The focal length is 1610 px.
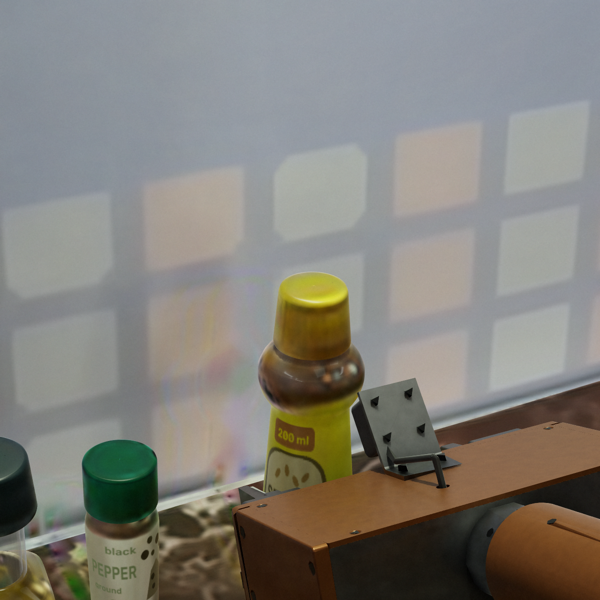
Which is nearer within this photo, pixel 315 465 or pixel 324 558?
pixel 324 558

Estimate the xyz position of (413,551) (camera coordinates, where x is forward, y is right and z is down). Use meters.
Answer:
(0.592, 0.041, 0.092)

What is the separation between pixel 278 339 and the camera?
73.2 centimetres

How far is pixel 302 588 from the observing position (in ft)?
1.948

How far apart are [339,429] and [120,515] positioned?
112 millimetres

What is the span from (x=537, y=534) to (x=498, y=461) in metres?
0.096

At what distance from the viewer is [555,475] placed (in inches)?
24.37

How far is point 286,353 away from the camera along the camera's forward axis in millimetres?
730

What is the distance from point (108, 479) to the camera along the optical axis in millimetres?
754

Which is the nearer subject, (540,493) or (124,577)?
(540,493)

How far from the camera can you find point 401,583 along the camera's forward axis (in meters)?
0.591

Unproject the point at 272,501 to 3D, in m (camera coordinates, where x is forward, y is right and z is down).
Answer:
(0.649, -0.011, 0.081)

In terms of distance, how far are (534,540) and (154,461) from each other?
10.13 inches

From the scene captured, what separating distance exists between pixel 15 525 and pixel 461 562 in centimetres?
16.4

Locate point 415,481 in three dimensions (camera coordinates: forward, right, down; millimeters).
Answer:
(645, 46, 72)

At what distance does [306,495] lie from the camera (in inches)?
25.58

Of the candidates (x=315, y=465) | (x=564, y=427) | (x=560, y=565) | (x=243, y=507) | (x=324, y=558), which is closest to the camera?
(x=560, y=565)

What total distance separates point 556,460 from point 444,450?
61 millimetres

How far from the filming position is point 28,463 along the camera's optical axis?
1.894 ft

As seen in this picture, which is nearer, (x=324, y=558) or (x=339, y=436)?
(x=324, y=558)

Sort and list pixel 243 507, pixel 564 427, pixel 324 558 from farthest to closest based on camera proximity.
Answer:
pixel 564 427 → pixel 243 507 → pixel 324 558

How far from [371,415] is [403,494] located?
52 millimetres

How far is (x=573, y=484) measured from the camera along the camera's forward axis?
2.028ft
